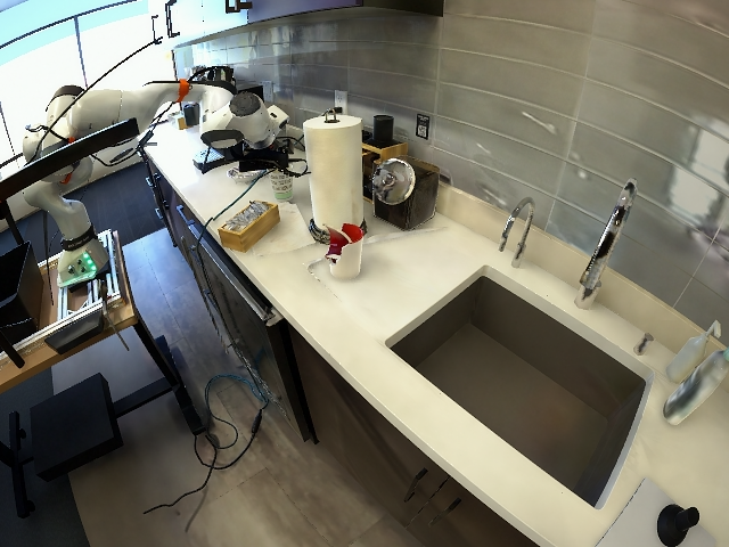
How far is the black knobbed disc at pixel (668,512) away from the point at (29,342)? Roughly 157.5 cm.
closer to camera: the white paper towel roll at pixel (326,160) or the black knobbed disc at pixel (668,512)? Closer: the black knobbed disc
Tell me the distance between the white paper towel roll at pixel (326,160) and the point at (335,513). approx 122.4 cm
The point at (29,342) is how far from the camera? The depth is 65.5 cm.
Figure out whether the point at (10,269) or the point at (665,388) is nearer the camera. I'd say the point at (665,388).
